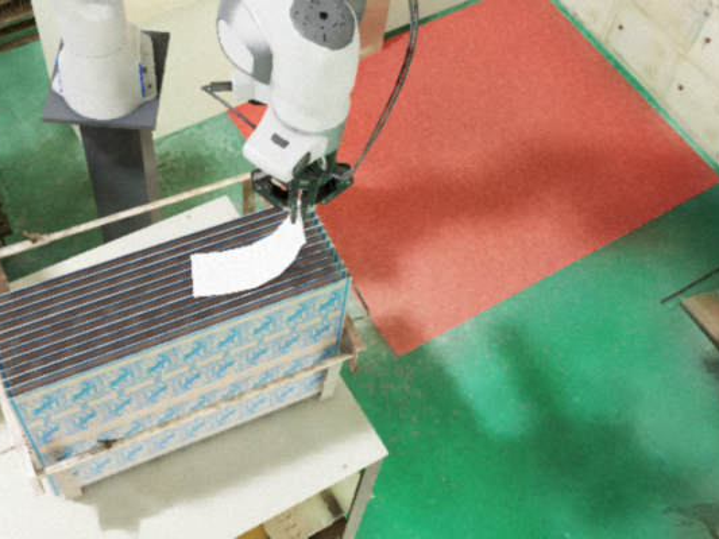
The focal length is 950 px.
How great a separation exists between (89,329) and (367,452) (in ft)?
1.839

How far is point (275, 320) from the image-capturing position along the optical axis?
1379 mm

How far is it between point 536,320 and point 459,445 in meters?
0.464

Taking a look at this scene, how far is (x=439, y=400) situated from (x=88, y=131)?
4.056 ft

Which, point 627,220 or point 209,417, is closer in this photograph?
point 209,417

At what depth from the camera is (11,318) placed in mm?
1303

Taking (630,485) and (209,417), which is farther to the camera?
(630,485)

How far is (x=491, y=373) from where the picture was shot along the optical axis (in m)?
2.654

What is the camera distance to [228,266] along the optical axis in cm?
135.5

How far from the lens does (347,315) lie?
59.84 inches

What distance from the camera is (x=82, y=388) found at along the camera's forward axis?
1287mm

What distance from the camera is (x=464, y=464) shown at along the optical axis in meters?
2.507

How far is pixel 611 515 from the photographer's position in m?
2.478

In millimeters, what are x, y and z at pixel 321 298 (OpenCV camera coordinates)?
(-55, 42, 1389)

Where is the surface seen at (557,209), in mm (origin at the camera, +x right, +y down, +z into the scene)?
(615, -186, 2970)

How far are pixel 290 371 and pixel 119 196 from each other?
2.210 ft

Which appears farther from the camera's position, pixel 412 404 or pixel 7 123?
pixel 7 123
